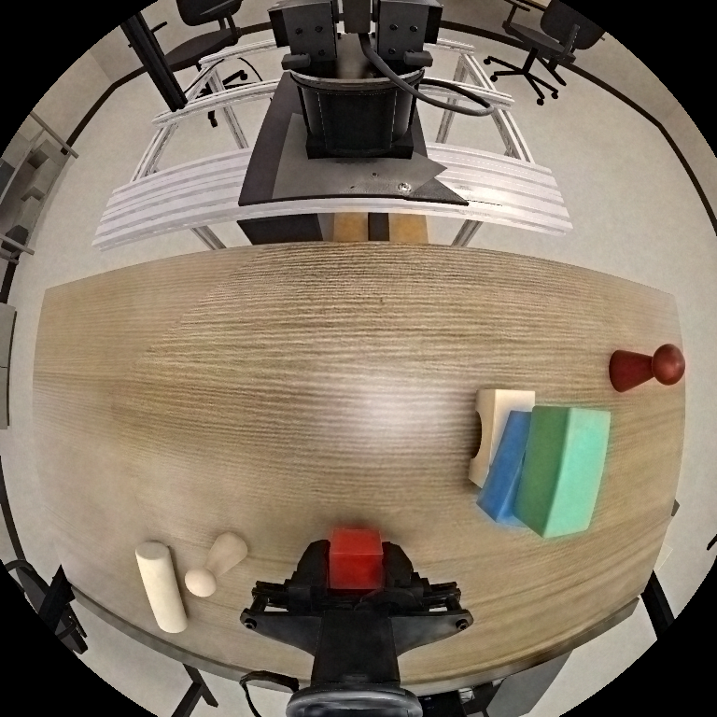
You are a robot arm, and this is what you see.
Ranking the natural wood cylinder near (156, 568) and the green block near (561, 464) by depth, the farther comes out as the natural wood cylinder.
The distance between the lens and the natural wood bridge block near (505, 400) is 5.8 inches.
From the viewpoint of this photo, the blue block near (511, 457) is 4.9 inches away.
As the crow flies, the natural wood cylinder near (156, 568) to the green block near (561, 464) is 10.6 inches.
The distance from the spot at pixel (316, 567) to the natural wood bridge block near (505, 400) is 5.4 inches.
